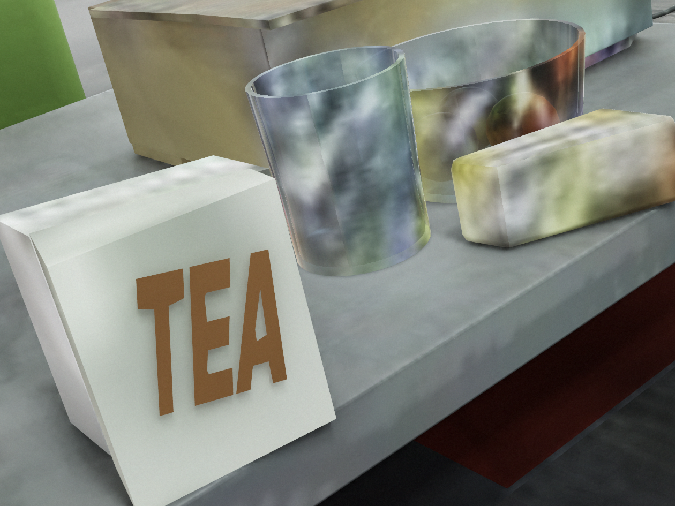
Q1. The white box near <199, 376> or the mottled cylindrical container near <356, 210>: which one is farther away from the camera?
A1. mottled cylindrical container

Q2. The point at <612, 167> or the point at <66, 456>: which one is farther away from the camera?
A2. point at <612, 167>

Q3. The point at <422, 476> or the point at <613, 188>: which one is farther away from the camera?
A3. point at <422, 476>

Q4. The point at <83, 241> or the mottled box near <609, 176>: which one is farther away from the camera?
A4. mottled box near <609, 176>

